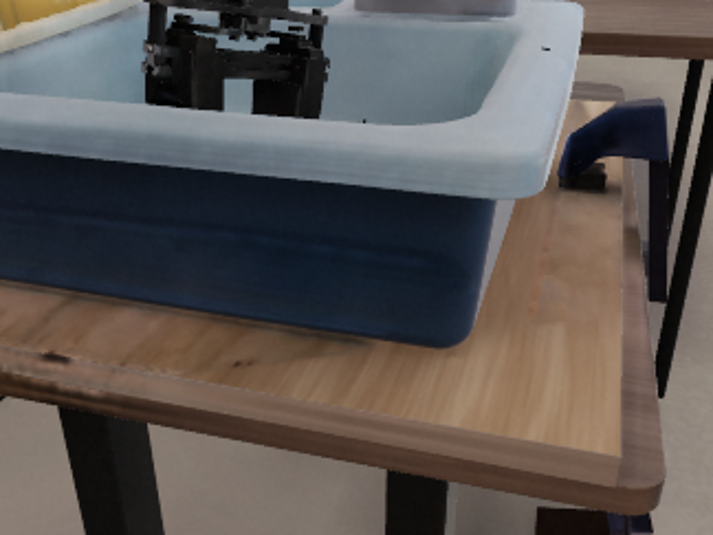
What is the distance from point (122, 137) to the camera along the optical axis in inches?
10.13

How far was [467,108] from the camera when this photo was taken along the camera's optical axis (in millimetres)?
418

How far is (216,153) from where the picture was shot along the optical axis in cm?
25.0

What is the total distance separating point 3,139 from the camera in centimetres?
27.1

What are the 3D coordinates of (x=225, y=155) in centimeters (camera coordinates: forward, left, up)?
(25.0, 4.1, 3.5)

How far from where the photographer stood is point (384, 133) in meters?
0.246

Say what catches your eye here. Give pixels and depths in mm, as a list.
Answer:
- dark blue clamp [641,117]: 406 mm

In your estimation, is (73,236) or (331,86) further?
(331,86)

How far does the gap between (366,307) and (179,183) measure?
0.079 metres

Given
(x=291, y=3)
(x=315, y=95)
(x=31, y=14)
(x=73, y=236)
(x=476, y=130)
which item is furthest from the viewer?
(x=291, y=3)

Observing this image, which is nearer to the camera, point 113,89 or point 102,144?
point 102,144

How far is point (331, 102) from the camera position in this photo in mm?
438

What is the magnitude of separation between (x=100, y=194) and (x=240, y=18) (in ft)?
0.278

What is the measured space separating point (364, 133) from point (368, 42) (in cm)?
19.1

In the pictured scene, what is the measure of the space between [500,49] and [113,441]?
1.431 ft

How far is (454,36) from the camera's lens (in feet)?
1.337

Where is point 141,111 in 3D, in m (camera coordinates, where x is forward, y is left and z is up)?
(0.269, 0.072, 0.053)

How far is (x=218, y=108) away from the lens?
0.302 metres
